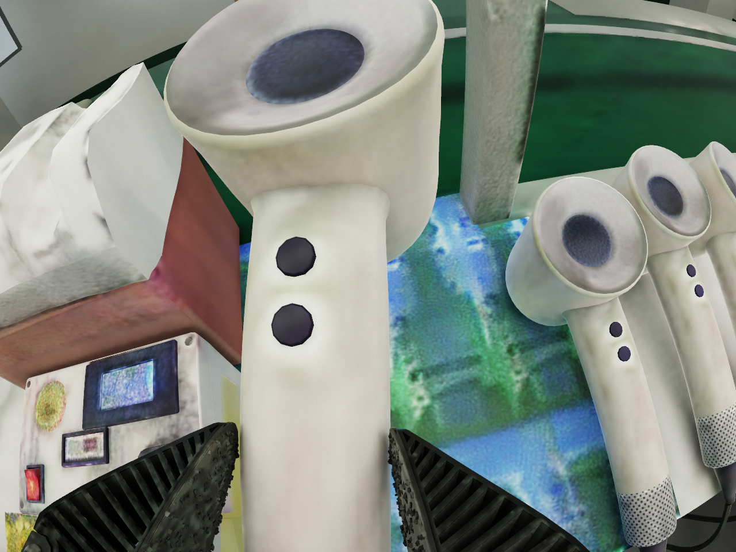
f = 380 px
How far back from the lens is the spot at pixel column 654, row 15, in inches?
~27.0 inches
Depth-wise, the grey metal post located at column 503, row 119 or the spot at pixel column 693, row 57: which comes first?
The grey metal post located at column 503, row 119
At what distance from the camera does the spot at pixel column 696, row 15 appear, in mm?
~734 millimeters
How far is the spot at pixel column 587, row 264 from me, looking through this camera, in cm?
~19.9 centimeters
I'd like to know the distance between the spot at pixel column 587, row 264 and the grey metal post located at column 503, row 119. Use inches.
~4.8 inches
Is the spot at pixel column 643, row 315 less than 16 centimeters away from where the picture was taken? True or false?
False
